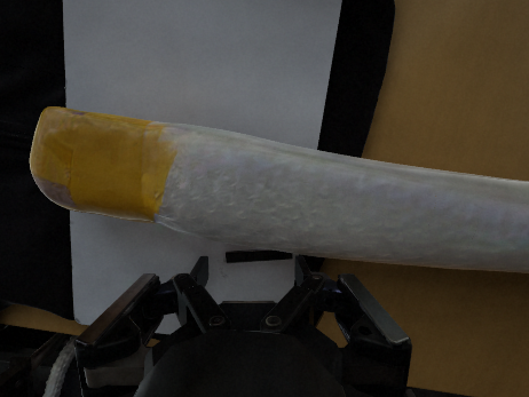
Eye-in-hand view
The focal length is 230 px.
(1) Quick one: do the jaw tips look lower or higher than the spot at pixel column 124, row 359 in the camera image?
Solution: Higher.
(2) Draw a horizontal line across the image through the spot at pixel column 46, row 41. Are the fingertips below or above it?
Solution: Below.
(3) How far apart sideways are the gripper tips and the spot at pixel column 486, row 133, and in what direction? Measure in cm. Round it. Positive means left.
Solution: -21
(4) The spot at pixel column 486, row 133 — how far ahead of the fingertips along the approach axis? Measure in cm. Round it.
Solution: 2
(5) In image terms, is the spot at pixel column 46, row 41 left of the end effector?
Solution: Yes.
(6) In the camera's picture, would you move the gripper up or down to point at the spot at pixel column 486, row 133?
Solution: up
